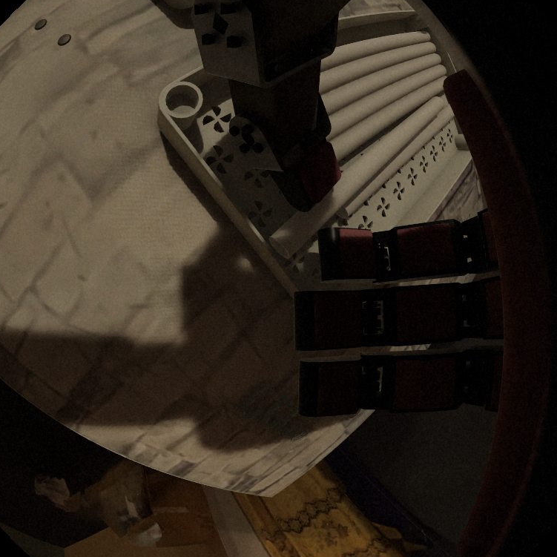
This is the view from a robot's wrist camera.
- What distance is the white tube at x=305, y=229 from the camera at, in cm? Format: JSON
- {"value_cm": 11.5}
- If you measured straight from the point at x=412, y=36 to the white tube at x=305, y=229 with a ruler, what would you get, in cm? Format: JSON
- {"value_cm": 21.2}
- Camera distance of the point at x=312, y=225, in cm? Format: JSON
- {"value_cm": 11.6}
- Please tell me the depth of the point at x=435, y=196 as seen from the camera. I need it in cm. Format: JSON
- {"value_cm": 18.3}
